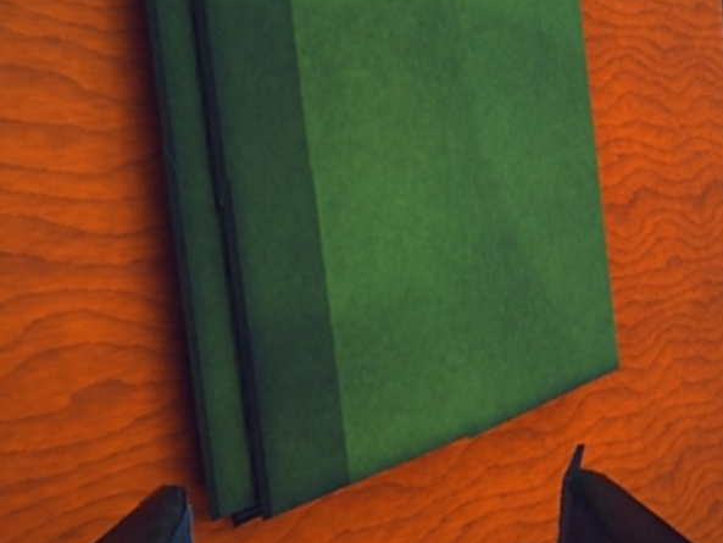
### So is point (641,315) further from the camera than 30 inches, would you say? (yes/no)
no

### Which has the larger depth value, the green cloth at pixel (418,68) or point (577,16)?
point (577,16)

### Point (666,140) to the green cloth at pixel (418,68), how far?
6.7 inches

### Who is nearer to the camera, point (211,386) or point (479,238)?
point (211,386)

### closest to cam between point (415,250) and point (666,140)?
point (415,250)

